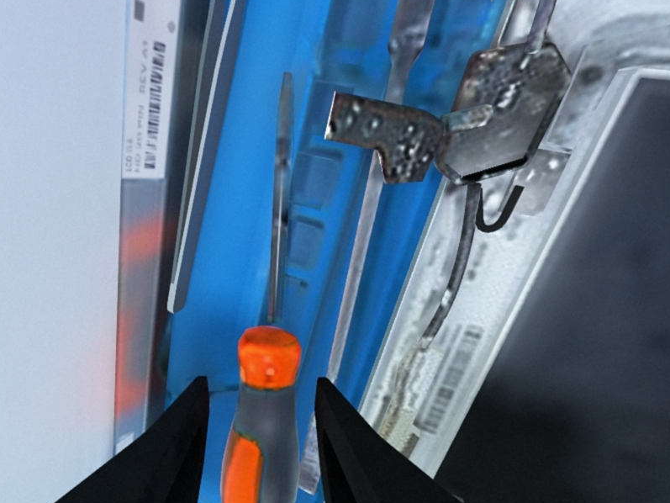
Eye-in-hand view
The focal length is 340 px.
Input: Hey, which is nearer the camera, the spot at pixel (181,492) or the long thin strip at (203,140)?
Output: The spot at pixel (181,492) is the nearer one.
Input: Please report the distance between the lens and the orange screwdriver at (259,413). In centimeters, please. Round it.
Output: The depth is 9 centimeters.
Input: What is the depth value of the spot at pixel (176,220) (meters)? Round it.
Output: I'd say 0.11 meters.
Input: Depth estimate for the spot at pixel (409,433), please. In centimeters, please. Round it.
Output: It's 10 centimeters away.
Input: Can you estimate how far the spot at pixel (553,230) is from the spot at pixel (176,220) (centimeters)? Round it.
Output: Looks like 10 centimeters.
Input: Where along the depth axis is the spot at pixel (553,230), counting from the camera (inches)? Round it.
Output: I'd say 3 inches.
